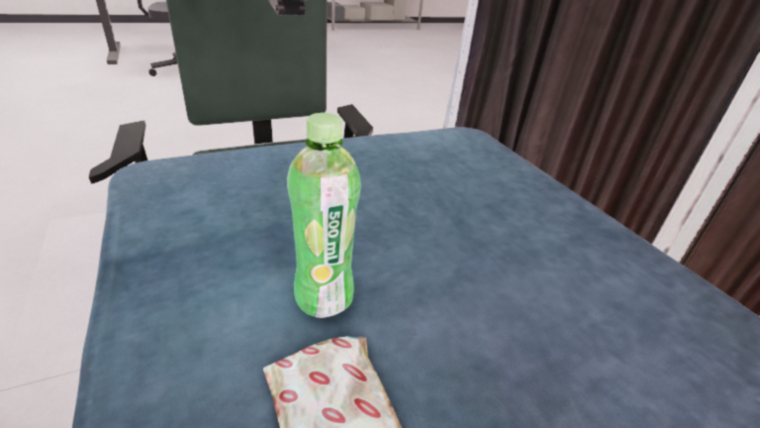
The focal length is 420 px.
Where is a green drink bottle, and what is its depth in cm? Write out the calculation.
Position in the image: (322, 255)
Opposite edges: (294, 227), (354, 227)
Size in pixels = 354 - 294 = 60 px
True size ≈ 5.6 cm
Distance from the camera = focal length * true size / size in pixels = 420 * 5.6 / 60 = 39.2 cm
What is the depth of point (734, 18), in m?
0.571
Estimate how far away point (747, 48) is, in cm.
56.9
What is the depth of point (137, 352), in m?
0.400
